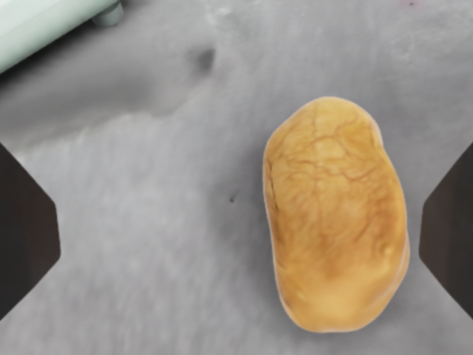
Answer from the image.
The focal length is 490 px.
**What's the grasp width for the brown potato? Roughly is fine.**
5 centimeters

**Compute the real length of the brown potato. Roughly is fine.**
9 centimeters

**Let me know the depth of the brown potato. Roughly is fine.**
16 centimeters

